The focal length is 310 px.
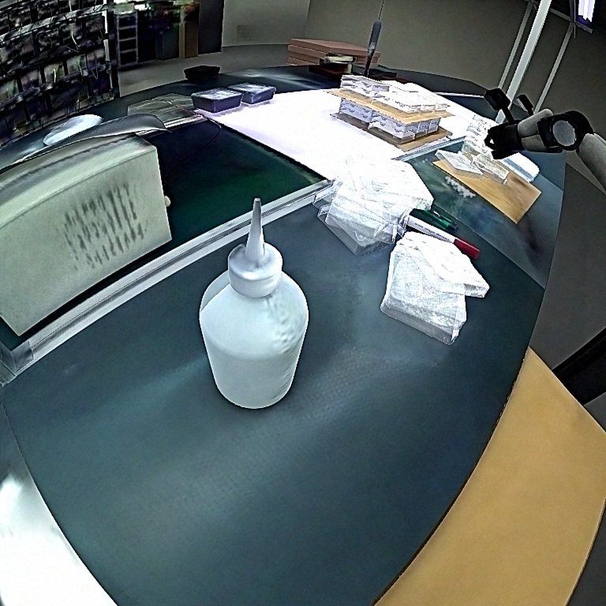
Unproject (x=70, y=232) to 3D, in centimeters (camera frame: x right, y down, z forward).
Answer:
(-24.6, -7.5, 26.3)

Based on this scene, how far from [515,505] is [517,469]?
4.3 cm

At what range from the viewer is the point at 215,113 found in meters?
0.690

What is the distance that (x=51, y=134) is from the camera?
1.816 ft

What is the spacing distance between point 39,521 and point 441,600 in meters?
0.385

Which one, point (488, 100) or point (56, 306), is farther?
point (488, 100)

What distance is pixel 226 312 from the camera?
0.187 meters

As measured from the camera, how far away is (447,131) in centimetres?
87.8

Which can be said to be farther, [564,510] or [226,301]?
[564,510]

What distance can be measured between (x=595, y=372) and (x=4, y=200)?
1.116 m

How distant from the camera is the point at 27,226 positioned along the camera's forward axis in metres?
0.216

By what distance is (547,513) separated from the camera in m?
0.231

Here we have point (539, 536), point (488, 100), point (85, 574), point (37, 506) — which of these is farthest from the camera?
point (488, 100)

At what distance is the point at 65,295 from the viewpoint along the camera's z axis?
301 millimetres

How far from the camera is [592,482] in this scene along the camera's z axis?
0.250 metres

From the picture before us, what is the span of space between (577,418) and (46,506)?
2.147 ft

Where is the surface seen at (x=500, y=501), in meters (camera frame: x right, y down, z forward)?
(0.214, 0.215, 0.244)

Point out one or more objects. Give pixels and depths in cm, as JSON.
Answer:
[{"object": "white plastic packaging", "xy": [465, 278], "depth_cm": 35.4}, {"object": "dark block", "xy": [261, 91], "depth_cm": 73.4}, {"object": "white plastic bottle", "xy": [270, 346], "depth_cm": 19.3}, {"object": "tan cardboard sheet", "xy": [524, 197], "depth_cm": 68.8}]
